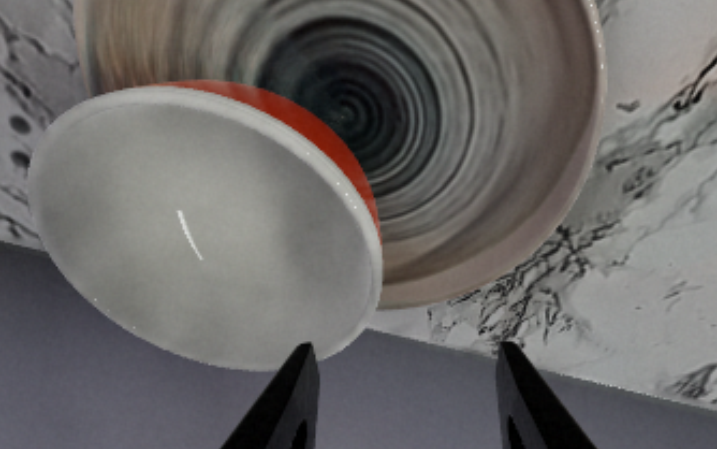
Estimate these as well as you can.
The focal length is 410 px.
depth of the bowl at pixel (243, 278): 20 centimeters.
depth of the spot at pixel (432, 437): 27 centimeters.
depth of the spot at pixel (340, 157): 13 centimeters.
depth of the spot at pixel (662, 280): 19 centimeters.
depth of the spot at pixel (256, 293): 20 centimeters.
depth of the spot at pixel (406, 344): 32 centimeters.
